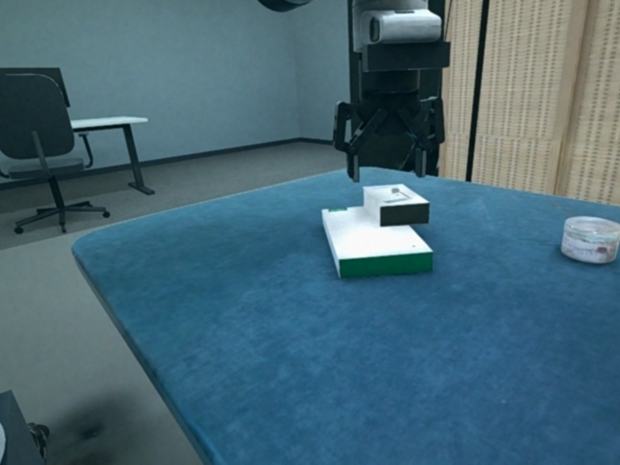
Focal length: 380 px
estimated 3D distance, the spot at pixel (597,429) to the spot at pixel (450,31): 146.4 cm.
3D dist the spot at pixel (243,194) to the spot at pixel (607,340): 66.2 cm.
camera-to-spot at pixel (243,194) distance: 81.0 cm.
depth at the spot at pixel (550,246): 47.1 cm.
range the spot at pixel (563,80) to the spot at pixel (557,77): 2.2 cm.
the spot at pixel (597,429) distance from lens: 22.5 cm.
the spot at pixel (450,31) depth estimate: 135.9 cm.
sensor-to-spot at pixel (557,77) distance: 107.7 cm.
